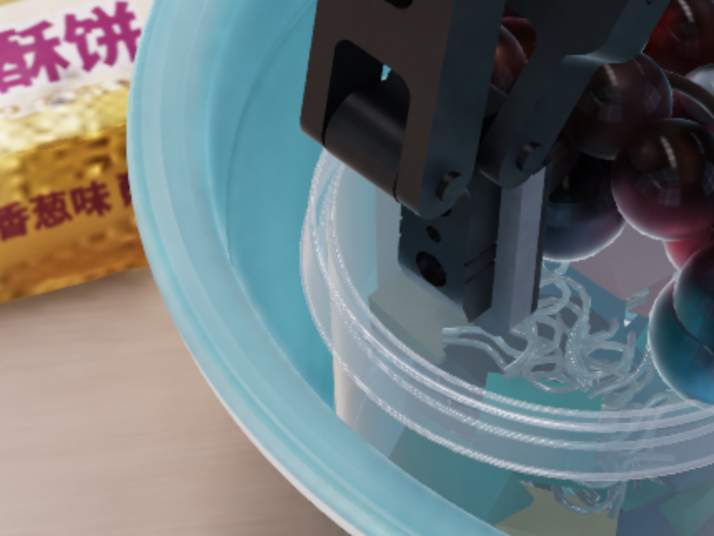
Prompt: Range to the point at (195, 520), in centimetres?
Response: 64.6cm, roughly.

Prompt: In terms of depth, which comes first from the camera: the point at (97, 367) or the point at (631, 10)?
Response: I'd say the point at (631, 10).

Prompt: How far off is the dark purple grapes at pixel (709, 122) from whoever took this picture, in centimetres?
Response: The depth is 59.7cm.

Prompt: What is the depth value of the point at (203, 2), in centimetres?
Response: Roughly 61.4cm.

